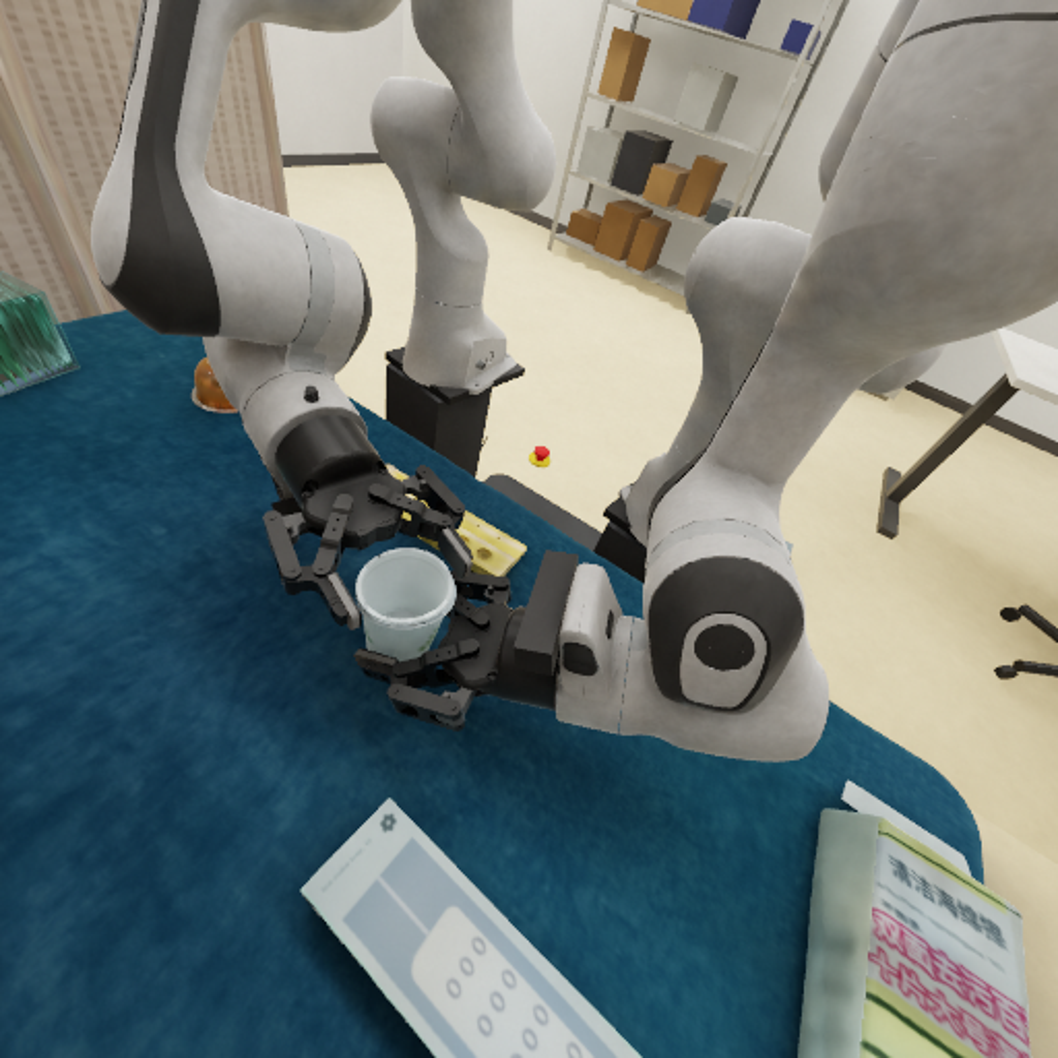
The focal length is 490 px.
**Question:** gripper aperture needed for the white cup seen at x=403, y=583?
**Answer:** 7.3 centimetres

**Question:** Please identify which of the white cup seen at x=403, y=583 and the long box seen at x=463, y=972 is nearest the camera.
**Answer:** the long box

